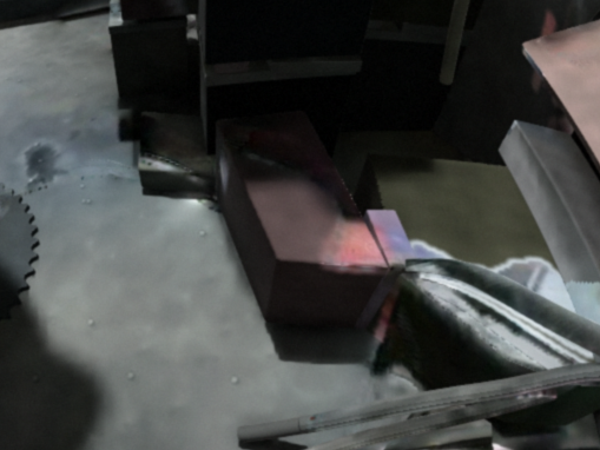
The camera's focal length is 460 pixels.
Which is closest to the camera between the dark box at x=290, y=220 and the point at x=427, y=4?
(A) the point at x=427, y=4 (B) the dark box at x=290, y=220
(B)
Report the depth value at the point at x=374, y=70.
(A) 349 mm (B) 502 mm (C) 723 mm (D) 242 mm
(A)
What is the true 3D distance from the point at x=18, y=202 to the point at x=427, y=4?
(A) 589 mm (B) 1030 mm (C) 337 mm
(C)
